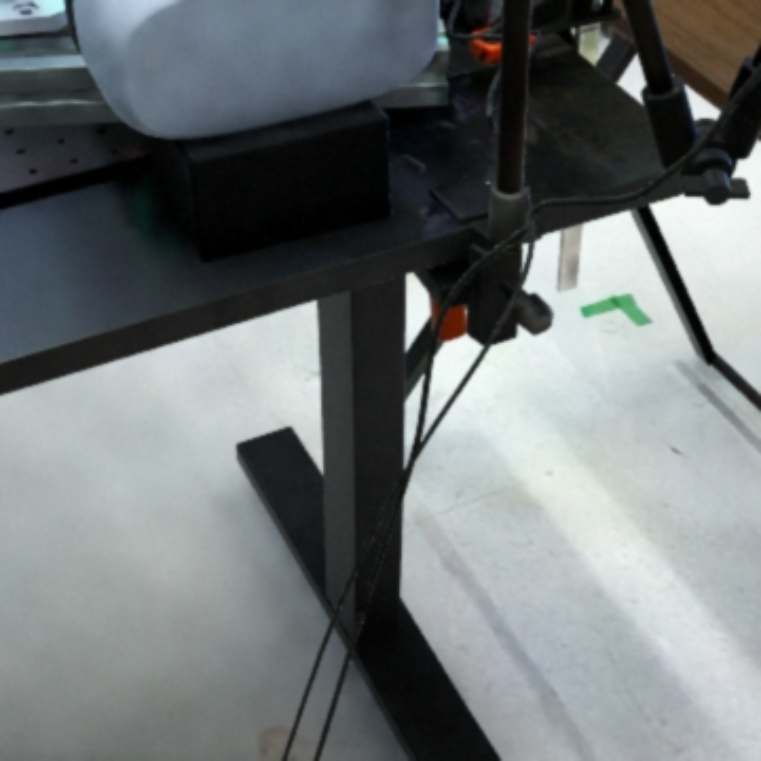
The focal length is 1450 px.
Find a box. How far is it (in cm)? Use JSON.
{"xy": [254, 178], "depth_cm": 78.1}
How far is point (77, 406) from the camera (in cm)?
178.5
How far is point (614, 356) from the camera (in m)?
1.86
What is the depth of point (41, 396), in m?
1.80
